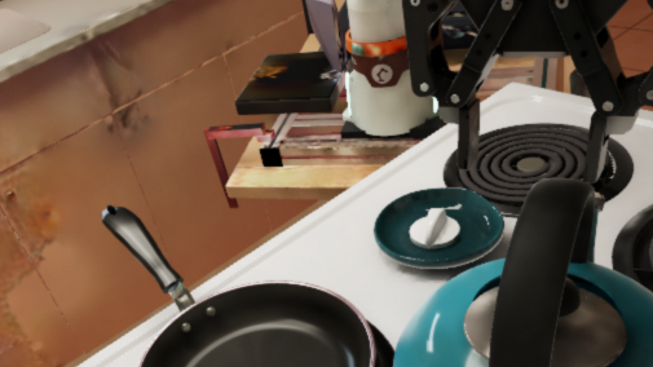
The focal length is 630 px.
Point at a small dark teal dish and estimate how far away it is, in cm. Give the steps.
Position in the image: (395, 228)
Edges: (373, 228), (504, 228)
Span in the image = 504 - 373 = 131 px
True span ~ 12.8 cm
Distance from the camera = focal length * true span / span in the image = 630 * 12.8 / 131 = 61.6 cm
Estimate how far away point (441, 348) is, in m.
0.425
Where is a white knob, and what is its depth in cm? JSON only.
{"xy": [433, 231], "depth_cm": 63.6}
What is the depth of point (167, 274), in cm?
61.8
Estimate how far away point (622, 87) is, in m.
0.311
